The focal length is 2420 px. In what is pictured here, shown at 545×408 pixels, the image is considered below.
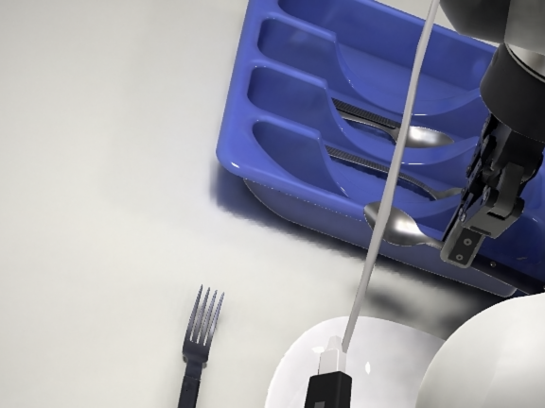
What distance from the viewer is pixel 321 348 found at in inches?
62.47

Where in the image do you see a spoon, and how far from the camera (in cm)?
(511, 280), 165.3 cm

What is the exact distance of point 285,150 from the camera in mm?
1756

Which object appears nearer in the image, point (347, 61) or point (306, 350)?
point (306, 350)

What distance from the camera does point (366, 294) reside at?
1.708 metres

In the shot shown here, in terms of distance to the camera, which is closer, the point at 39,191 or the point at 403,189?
the point at 39,191

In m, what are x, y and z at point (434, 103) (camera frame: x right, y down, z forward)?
(0.127, -0.079, 1.896)

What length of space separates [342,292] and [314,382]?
0.458m

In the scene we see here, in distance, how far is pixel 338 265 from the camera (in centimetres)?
172.1

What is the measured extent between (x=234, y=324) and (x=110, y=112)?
0.715 feet

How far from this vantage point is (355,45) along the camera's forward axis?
1937 millimetres

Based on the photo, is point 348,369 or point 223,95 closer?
point 348,369

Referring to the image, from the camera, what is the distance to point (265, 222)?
172.9 cm

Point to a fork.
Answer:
(189, 392)

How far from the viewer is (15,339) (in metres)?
1.543

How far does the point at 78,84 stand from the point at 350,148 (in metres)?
0.214

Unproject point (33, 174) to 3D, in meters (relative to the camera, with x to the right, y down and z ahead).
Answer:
(-0.165, -0.021, 1.676)

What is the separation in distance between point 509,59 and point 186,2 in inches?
17.07

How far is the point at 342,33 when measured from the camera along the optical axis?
6.337 feet
